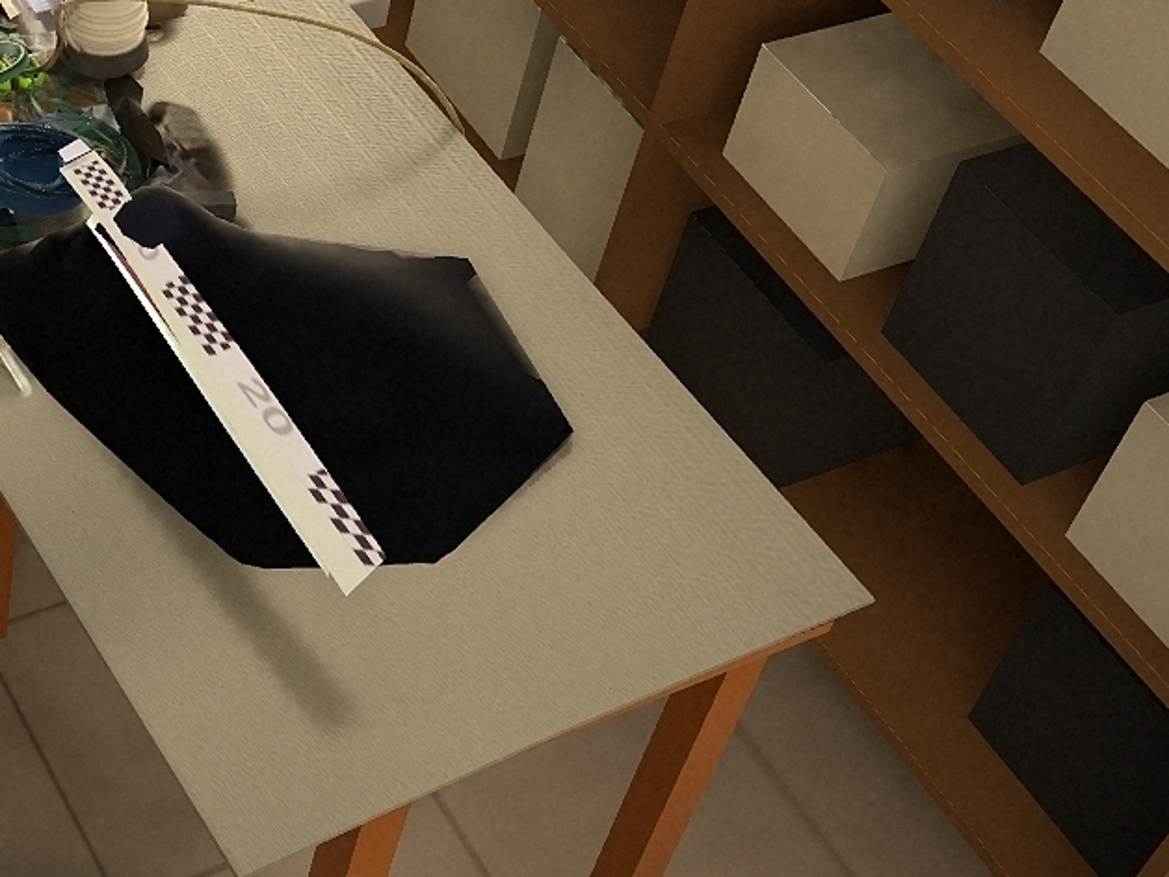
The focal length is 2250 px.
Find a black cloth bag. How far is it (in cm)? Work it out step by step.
Pixel: (426, 415)
Endpoints: (76, 159), (477, 527)
Span in pixels = √((477 − 76)² + (527 − 159)²) = 544 px
Real span ≈ 49.4 cm
Distance from the camera = focal length × real span / span in pixels = 2250 × 49.4 / 544 = 204.3 cm
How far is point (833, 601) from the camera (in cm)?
191.1
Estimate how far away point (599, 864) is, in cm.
220.4
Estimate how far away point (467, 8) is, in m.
3.319
